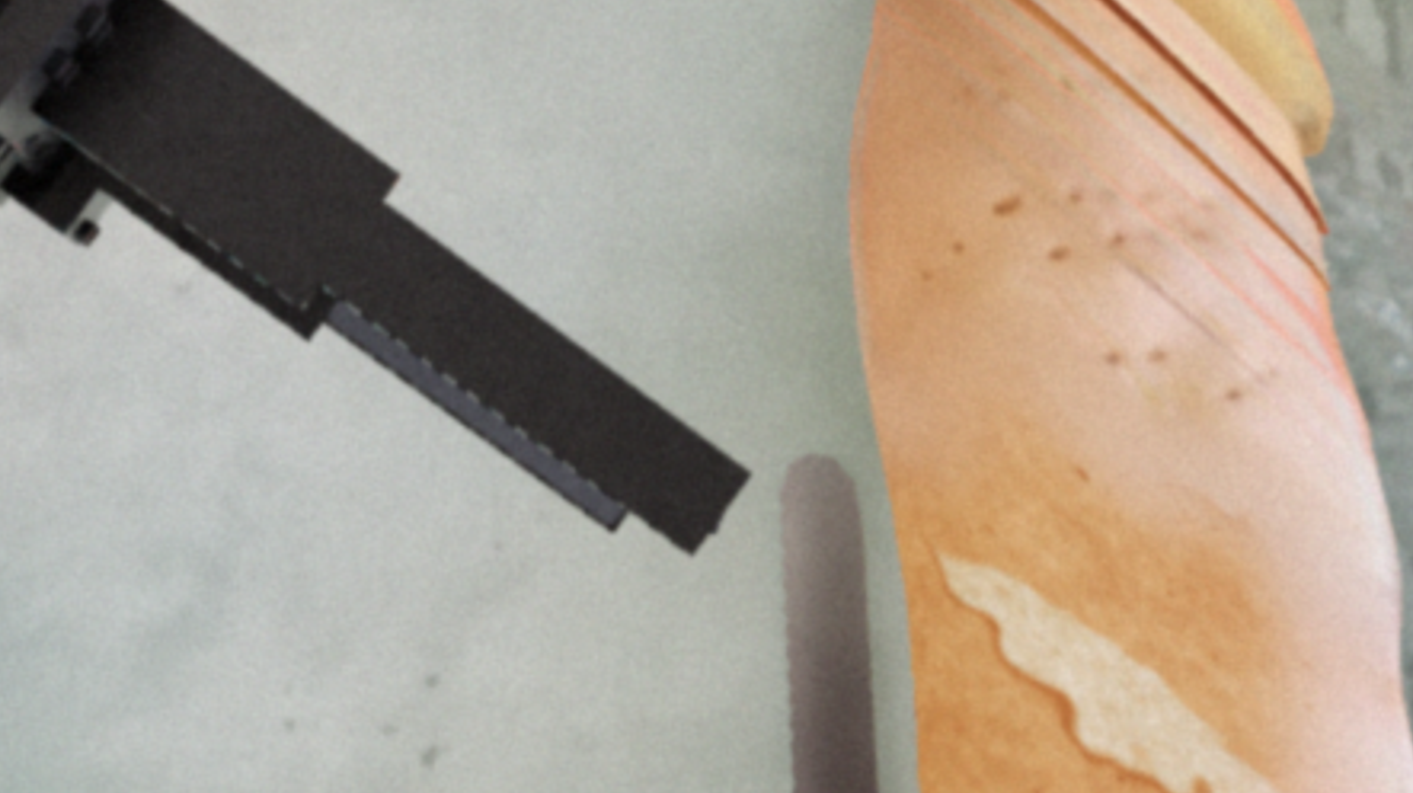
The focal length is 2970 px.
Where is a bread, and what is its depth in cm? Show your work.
Position in the image: (1037, 142)
Opposite edges: (876, 13), (1364, 420)
Size in the image = √((1364 - 876)² + (420 - 13)²) = 635 px
Physical size ≈ 14.4 cm
Distance = focal length · physical size / size in the image = 2970 · 14.4 / 635 = 67.4 cm
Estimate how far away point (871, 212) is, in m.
0.660
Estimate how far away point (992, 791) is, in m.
0.586
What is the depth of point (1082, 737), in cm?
58.0
